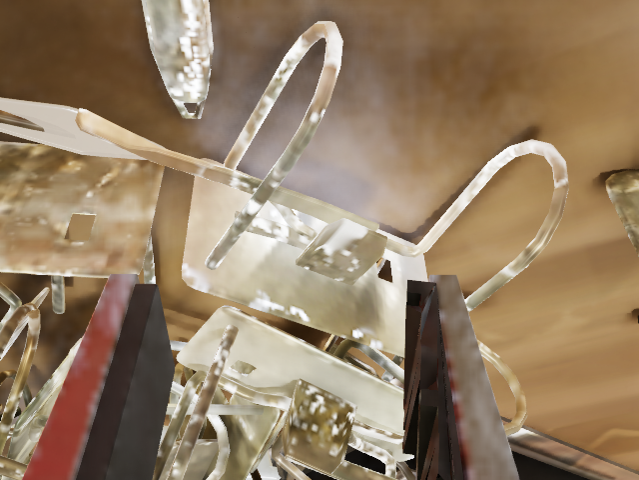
Forward gap along the gripper's axis between gripper tips and the silver metal strip @ (192, 41)? [cm] About 11.3 centimetres
Is the spot at (476, 261) within a radius of 30 centimetres around the gripper fingertips? Yes
Is it a move to the right to line the TCP up with the silver metal strip @ (192, 41)? No
Which is the closer one to the gripper tips, the metal clip @ (243, 257) or the spot at (80, 326)? The metal clip @ (243, 257)
For the next grasp on the spot at (213, 64), shift left or shift right? Left
